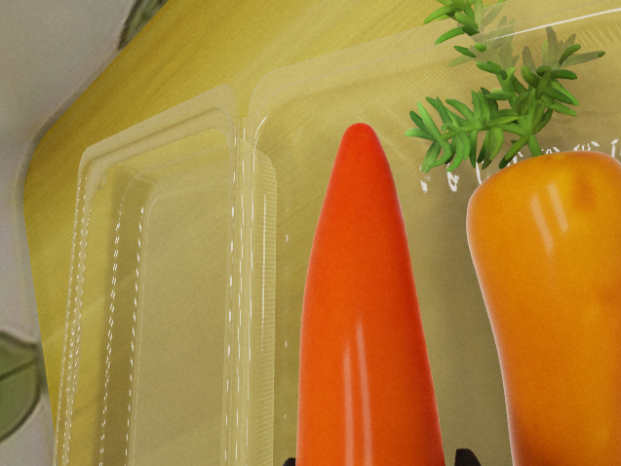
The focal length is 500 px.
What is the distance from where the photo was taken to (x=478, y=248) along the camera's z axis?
0.129 meters

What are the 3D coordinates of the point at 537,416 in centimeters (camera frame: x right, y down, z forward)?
(5.4, 4.4, 12.0)

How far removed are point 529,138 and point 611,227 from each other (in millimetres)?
32

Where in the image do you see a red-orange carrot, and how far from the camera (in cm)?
(395, 439), 9.8 cm

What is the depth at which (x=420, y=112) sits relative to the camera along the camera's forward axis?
0.427 feet

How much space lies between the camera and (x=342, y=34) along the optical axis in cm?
20.8

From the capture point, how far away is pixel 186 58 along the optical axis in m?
0.271

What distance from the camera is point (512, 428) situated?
13.0 cm

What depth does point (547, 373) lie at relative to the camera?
0.384ft

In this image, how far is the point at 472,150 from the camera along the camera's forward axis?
0.128 meters

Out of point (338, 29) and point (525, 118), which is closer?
point (525, 118)

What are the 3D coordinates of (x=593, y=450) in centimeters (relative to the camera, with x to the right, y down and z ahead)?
(6.5, 5.0, 11.4)

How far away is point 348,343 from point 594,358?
2.28 inches

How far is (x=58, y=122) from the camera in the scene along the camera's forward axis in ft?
1.142

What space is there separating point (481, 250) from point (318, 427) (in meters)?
0.059

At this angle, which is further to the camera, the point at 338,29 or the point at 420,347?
the point at 338,29

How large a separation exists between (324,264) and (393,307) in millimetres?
19

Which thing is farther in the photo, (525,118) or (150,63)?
(150,63)
